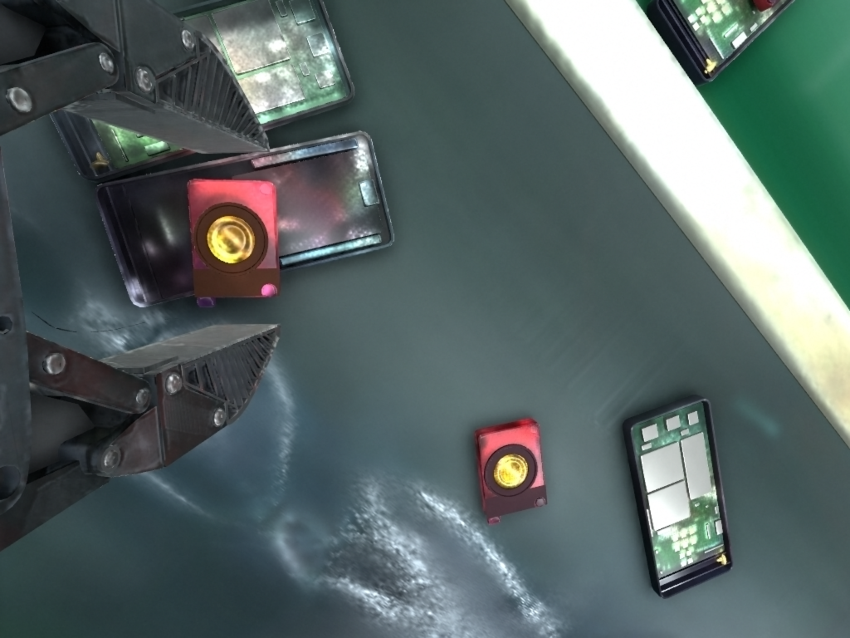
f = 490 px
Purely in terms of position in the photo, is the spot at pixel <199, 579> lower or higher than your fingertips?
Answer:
lower
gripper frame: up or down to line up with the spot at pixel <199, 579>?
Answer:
down
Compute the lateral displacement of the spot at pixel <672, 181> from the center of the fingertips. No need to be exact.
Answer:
7 inches to the right
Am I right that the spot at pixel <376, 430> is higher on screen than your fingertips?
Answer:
no
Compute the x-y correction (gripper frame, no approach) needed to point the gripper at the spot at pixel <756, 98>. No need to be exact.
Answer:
9 inches to the right, then 3 inches up
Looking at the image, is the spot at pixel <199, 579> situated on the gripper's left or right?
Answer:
left
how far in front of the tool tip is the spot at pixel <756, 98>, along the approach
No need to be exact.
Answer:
5 inches
